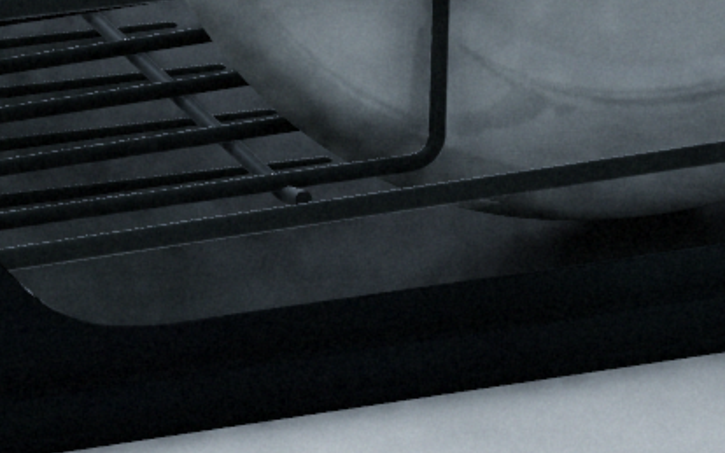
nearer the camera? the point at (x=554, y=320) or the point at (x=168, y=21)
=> point at (x=554, y=320)
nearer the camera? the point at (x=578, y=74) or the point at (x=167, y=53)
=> point at (x=578, y=74)
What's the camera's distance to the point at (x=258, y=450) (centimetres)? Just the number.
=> 74.4
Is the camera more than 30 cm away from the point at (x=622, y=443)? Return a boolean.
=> true
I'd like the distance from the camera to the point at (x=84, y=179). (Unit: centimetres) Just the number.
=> 84.3
